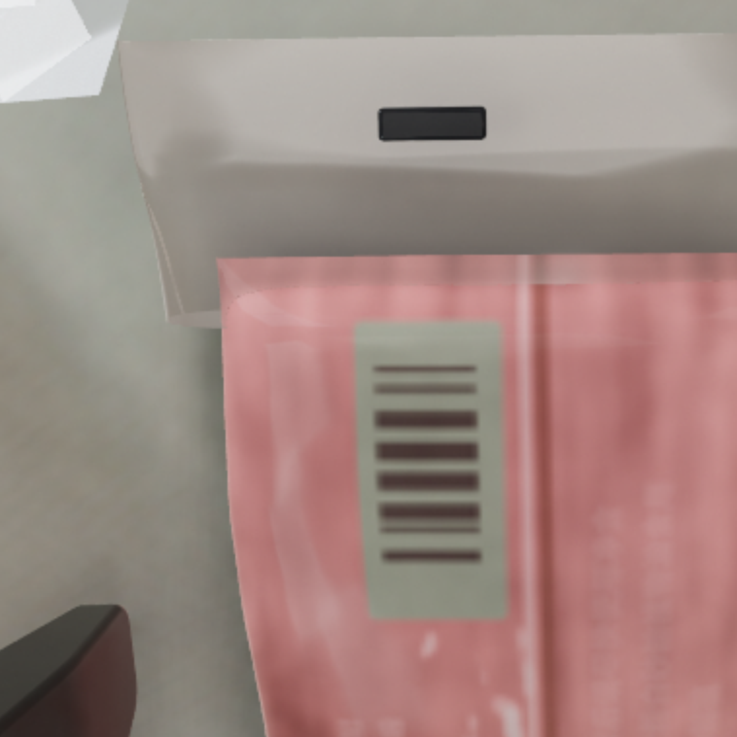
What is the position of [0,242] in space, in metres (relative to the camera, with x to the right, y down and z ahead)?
(-0.036, -0.013, 0.123)

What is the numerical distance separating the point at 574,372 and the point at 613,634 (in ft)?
0.085

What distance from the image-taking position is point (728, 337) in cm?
10.3

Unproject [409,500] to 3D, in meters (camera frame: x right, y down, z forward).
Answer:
(0.004, 0.012, 0.109)

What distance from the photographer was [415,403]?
4.21 inches

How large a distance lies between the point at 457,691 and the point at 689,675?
2.2 cm

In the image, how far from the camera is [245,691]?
13.3 cm

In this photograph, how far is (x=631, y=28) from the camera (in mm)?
108

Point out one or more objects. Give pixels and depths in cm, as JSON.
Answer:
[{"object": "pink snack pack", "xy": [456, 310], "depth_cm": 10.6}]

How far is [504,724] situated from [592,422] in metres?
0.032

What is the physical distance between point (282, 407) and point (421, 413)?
0.042 feet

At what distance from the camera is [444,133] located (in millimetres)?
107

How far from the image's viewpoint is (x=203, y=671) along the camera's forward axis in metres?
0.133

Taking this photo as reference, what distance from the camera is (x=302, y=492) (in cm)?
11.1

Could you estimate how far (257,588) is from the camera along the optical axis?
0.116m
